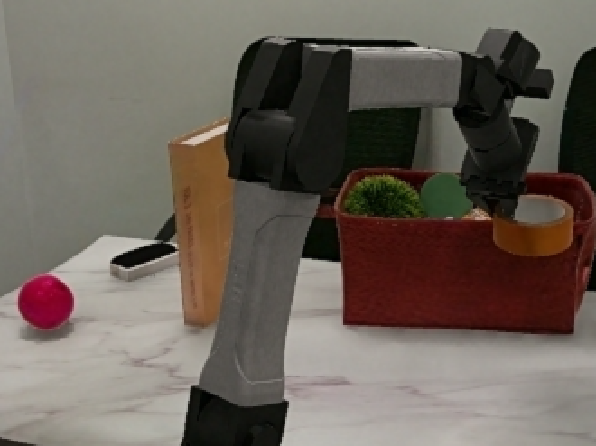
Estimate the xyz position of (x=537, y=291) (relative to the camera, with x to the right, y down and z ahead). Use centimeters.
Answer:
(32.6, 9.3, 138.7)

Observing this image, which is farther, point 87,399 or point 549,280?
point 549,280

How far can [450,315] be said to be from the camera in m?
1.42

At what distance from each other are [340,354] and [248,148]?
520 millimetres

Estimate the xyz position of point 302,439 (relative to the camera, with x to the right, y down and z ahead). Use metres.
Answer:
(0.005, 0.244, 1.157)

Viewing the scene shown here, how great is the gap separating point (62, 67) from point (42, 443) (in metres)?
1.63

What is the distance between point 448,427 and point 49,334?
592mm

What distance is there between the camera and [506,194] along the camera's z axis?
1.18m

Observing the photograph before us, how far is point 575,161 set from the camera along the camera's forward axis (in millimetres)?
2061

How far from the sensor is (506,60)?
1115mm

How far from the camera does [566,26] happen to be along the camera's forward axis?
83.90 inches

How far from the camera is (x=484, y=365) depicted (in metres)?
1.32

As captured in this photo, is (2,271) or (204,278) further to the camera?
(2,271)

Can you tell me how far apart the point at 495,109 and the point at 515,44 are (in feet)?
0.26

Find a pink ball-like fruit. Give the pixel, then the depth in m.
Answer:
(49, 311), 1.427 m

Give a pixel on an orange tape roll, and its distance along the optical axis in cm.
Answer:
[533,237], 119.3 cm

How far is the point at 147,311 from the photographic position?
1522mm

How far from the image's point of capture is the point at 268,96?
0.92 meters
